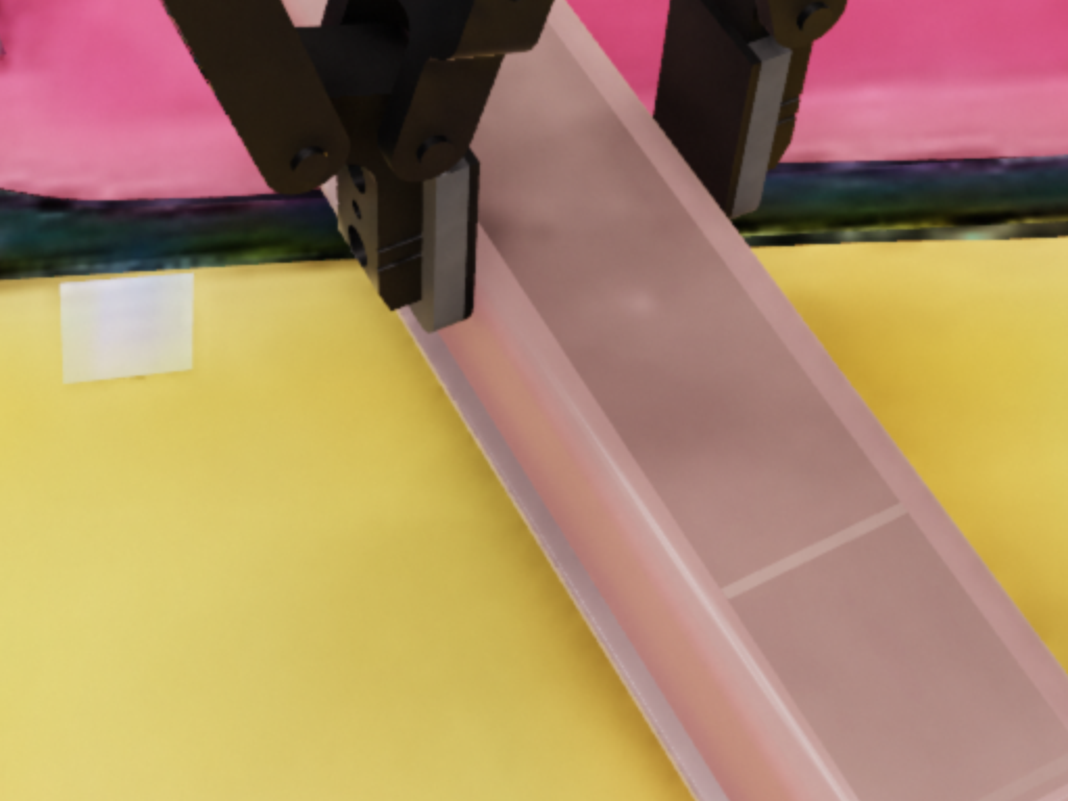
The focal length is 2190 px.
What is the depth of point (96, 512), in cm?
35.3
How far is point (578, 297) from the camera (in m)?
0.32
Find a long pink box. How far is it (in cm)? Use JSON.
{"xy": [854, 774], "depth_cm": 27.4}
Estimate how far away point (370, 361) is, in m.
0.37
